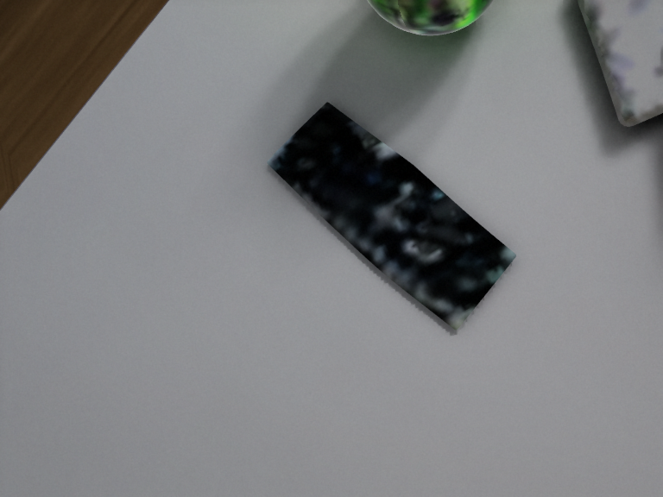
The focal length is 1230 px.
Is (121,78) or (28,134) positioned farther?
(28,134)

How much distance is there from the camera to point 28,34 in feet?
5.05

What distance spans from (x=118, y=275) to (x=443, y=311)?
14.9cm

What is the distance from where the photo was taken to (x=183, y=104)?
0.55 m

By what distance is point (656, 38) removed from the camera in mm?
473

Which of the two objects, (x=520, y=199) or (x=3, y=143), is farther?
(x=3, y=143)

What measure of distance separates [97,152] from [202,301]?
0.09 meters

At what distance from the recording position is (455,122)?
1.647ft

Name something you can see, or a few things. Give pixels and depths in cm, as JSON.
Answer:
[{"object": "dark strip", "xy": [442, 276], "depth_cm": 48.4}]

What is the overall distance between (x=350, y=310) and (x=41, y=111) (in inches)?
42.71

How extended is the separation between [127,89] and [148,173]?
1.75 inches

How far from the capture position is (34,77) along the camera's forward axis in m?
1.52

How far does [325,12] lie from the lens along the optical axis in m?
0.54

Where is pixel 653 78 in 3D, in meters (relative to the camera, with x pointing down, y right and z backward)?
(-0.064, 0.123, -0.468)

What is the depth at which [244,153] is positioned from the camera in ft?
1.75

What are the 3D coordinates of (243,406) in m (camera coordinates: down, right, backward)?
(0.064, -0.036, -0.501)

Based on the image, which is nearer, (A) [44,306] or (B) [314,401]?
(B) [314,401]

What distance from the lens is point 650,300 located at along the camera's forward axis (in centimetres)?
45.6
